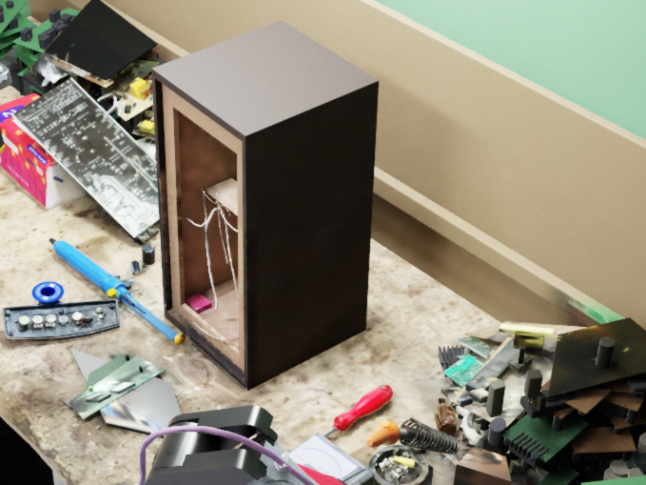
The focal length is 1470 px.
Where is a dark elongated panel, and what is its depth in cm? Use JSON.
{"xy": [57, 325], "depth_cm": 224.0}
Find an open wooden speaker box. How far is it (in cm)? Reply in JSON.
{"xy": [273, 270], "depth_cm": 203.9}
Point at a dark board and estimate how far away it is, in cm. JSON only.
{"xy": [597, 356], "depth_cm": 195.3}
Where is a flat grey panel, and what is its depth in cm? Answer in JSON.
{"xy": [139, 408], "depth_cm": 210.5}
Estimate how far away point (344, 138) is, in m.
1.994
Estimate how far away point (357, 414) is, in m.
2.077
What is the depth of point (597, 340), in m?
1.980
